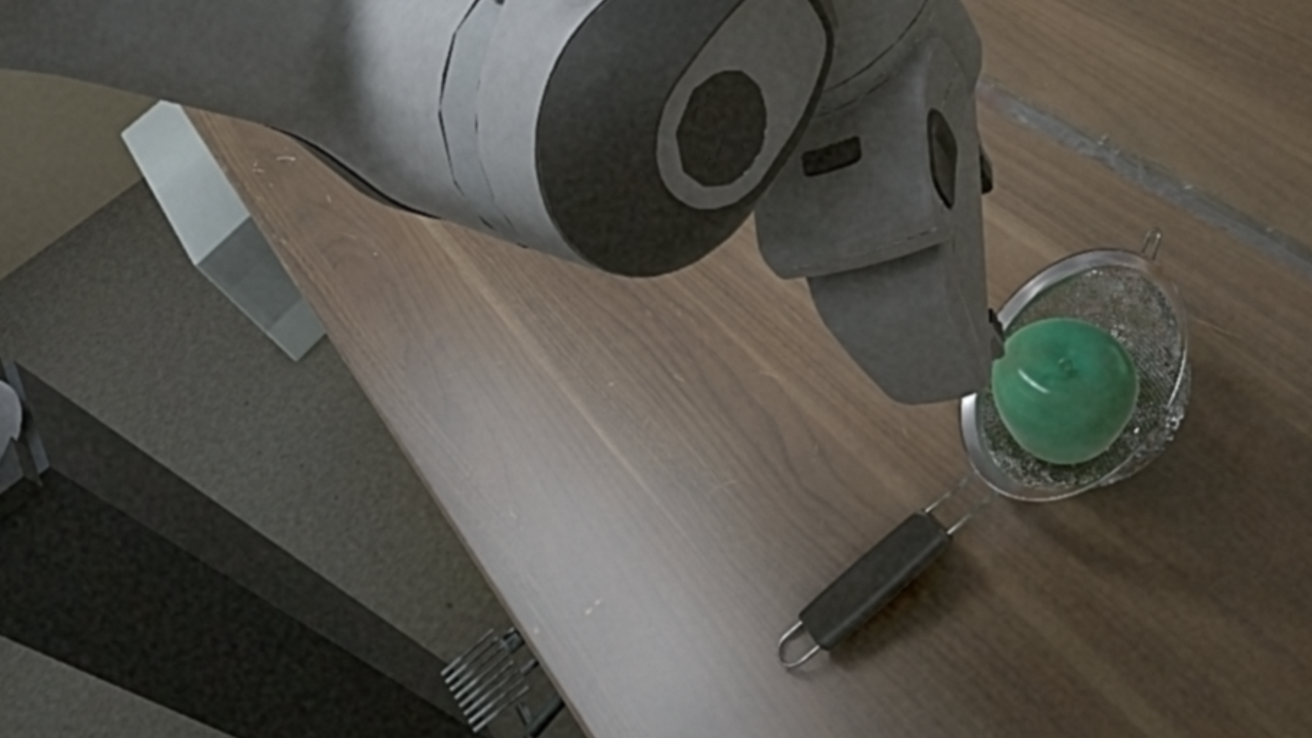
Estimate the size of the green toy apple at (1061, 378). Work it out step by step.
Real size ≈ 7.4 cm
Endpoints: (1034, 323), (1099, 453)
Apparent size = √((1099 − 1034)² + (453 − 323)²) = 145 px
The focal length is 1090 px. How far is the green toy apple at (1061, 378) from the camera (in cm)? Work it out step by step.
Distance = focal length × real size / apparent size = 1090 × 7.4 / 145 = 55.6 cm
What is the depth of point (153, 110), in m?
2.119
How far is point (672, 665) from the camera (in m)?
0.597
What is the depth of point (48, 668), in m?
1.804
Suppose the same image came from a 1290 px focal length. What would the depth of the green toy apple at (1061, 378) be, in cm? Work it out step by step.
Distance = focal length × real size / apparent size = 1290 × 7.4 / 145 = 65.8 cm
